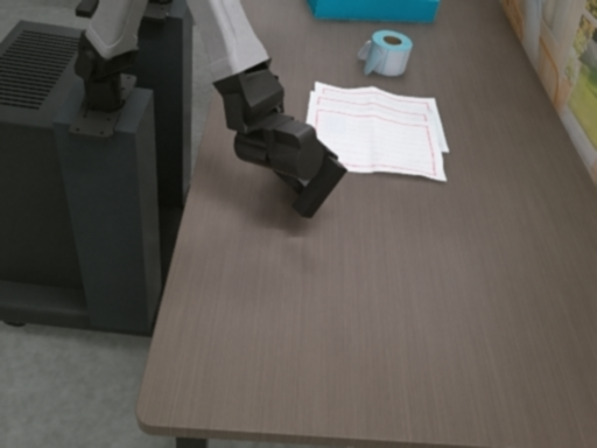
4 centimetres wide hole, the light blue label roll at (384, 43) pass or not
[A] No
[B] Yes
[A] No

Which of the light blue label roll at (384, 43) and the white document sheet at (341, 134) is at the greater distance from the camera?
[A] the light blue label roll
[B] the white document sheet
[A] the light blue label roll

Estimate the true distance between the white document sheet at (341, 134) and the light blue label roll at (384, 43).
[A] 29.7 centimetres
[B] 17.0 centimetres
[A] 29.7 centimetres

